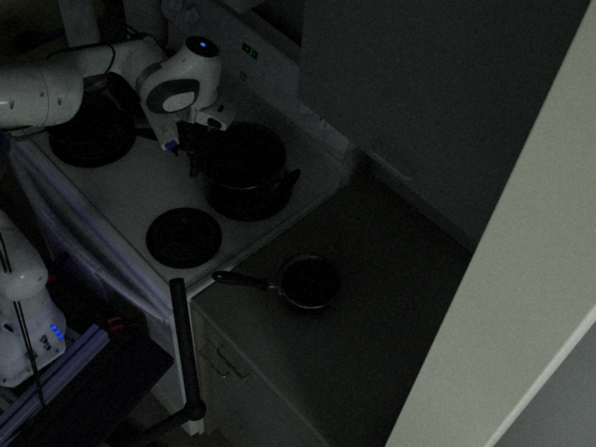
camera-to-surface at (x=472, y=295) distance: 0.75 m
the black pan seen at (x=246, y=279) z-depth: 1.64 m
est. distance the small round cookware seen at (x=306, y=270) to the black pot seen at (x=260, y=199): 0.28 m
the small round cookware seen at (x=306, y=270) distance from viewpoint: 1.63 m
sensor-to-black pot seen at (x=260, y=199) distance: 1.82 m
d(the surface at (x=504, y=99), the surface at (x=472, y=295)): 0.42 m
additional distance the surface at (x=160, y=183) beyond the surface at (x=504, y=99): 0.85 m
deeper object, the surface at (x=107, y=237) vs the surface at (x=583, y=224): the surface at (x=107, y=237)
